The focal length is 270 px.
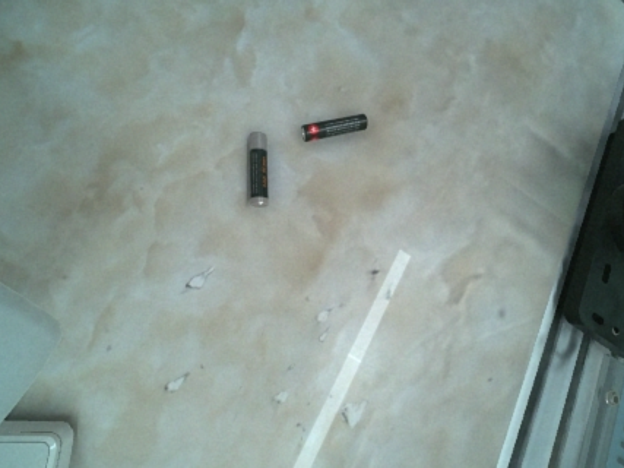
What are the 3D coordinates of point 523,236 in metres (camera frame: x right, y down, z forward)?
(0.160, 0.002, 0.190)

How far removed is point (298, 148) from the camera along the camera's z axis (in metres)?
0.169

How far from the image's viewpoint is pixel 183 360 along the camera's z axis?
141 millimetres

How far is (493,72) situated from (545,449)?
0.920ft

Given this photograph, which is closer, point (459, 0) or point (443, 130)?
point (443, 130)

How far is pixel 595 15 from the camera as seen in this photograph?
24.3cm

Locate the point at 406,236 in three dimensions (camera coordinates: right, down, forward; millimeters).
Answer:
(64, 1, 174)

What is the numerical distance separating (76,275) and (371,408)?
0.173 meters

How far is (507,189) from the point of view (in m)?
0.194

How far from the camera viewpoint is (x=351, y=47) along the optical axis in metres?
0.187

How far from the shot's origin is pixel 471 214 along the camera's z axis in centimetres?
18.5

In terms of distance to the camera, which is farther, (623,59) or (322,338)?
(623,59)

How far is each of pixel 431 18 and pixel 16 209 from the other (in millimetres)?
295

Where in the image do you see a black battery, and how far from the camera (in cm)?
(323, 133), 16.4 cm

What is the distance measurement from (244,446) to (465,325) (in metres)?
0.149

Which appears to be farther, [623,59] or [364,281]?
[623,59]

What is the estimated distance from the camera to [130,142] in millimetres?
153

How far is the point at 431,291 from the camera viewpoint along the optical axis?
0.171 metres
